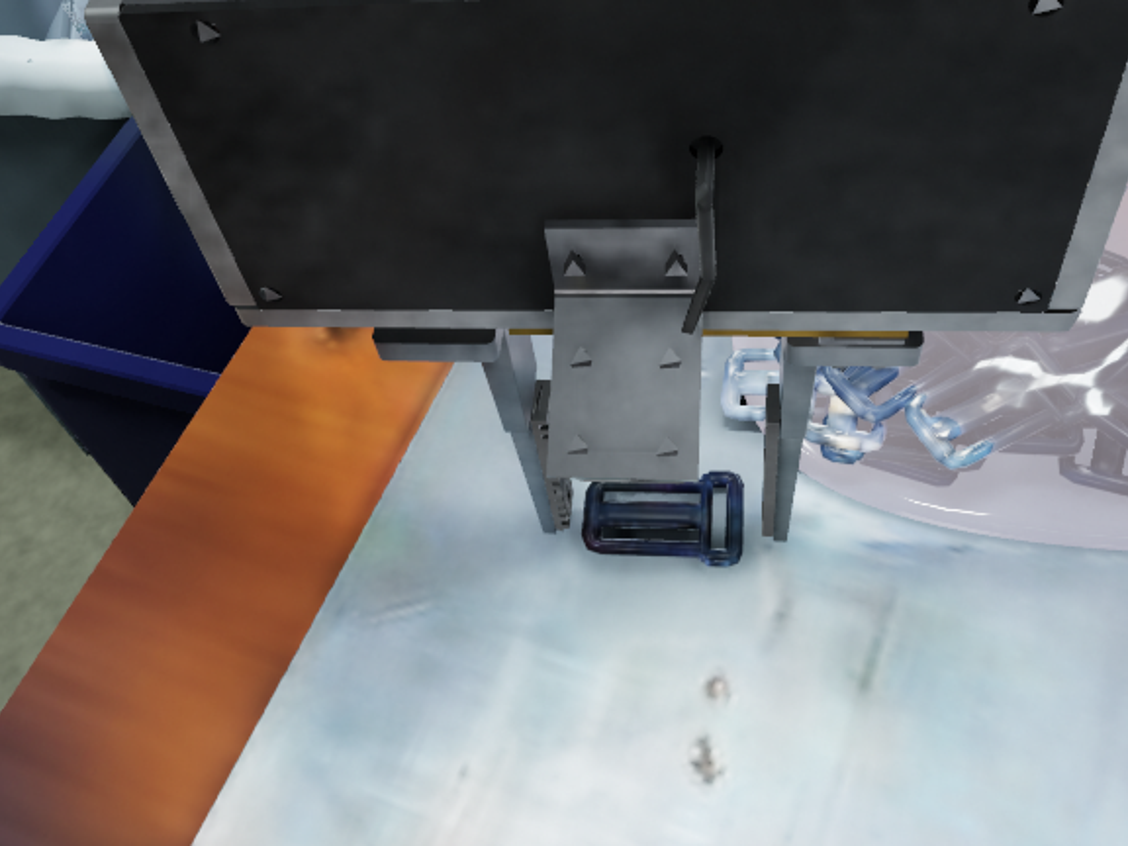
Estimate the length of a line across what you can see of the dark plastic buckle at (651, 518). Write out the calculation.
Real size ≈ 4.3 cm
Edges: (583, 518), (743, 518)
Size in pixels = 743 - 583 = 160 px
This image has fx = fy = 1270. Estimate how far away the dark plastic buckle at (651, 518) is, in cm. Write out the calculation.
Distance from the camera = focal length * real size / size in pixels = 1270 * 4.3 / 160 = 34.1 cm
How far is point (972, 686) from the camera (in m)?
0.312
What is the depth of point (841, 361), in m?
0.248
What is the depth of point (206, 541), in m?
0.372
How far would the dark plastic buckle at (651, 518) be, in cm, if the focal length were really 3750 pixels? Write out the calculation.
Distance from the camera = focal length * real size / size in pixels = 3750 * 4.3 / 160 = 100.8 cm
